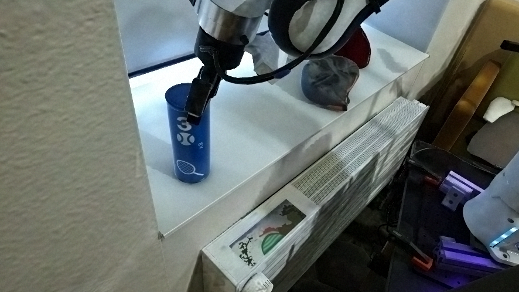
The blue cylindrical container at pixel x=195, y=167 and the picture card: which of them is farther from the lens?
The picture card
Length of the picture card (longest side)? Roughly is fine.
8 inches
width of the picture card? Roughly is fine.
3 inches
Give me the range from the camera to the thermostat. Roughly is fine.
29 inches
